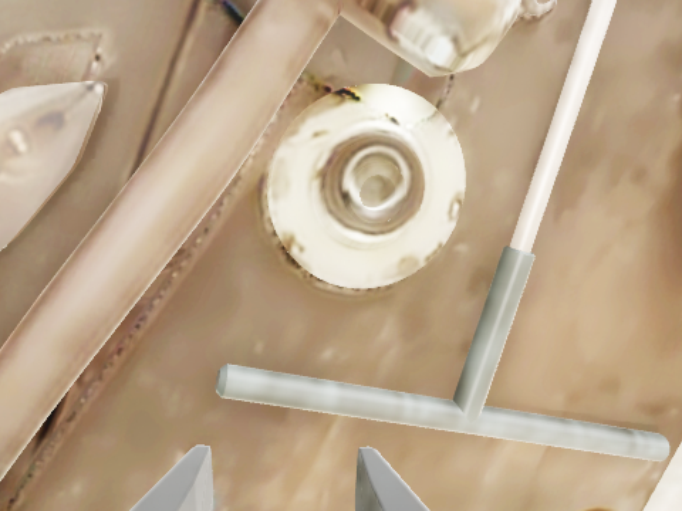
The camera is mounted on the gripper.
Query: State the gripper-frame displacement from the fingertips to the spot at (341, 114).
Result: The spot at (341, 114) is 1.5 centimetres right, 5.5 centimetres up and 8.7 centimetres forward.
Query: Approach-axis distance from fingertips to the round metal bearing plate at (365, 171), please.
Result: 8.0 centimetres along the approach axis.
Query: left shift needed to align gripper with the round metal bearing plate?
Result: No
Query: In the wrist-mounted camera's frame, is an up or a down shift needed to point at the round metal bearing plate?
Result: Up.
